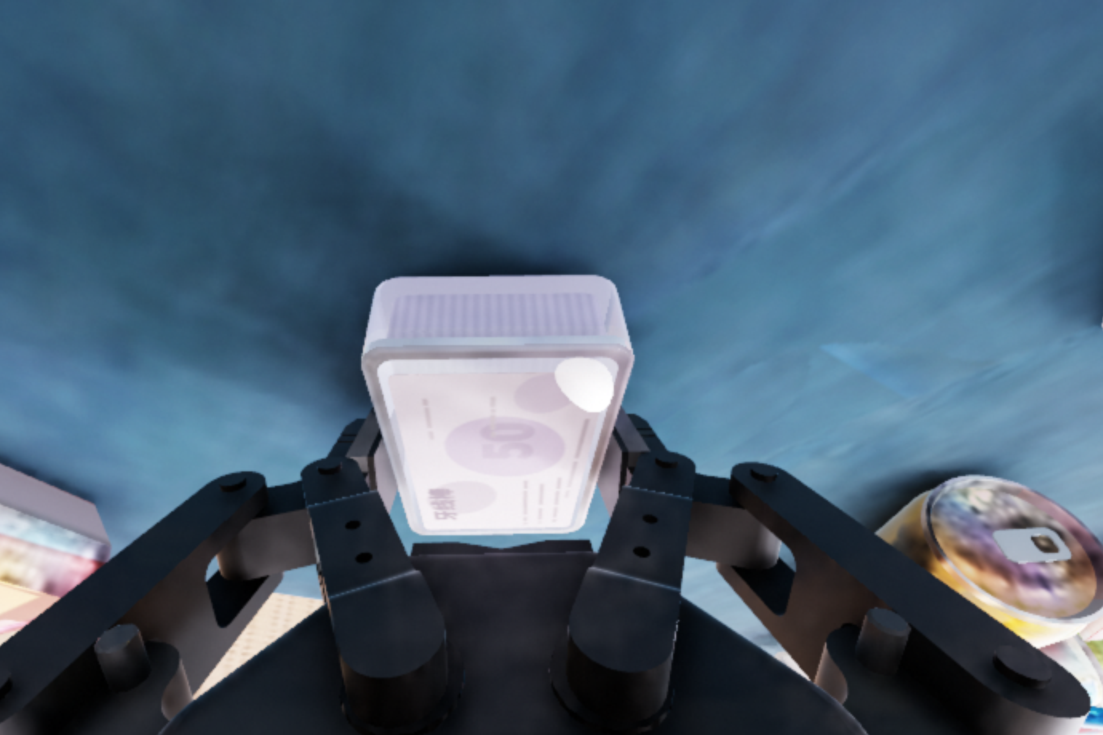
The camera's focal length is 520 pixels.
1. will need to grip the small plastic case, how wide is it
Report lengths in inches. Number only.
2.2
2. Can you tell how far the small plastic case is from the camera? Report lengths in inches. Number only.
4.4
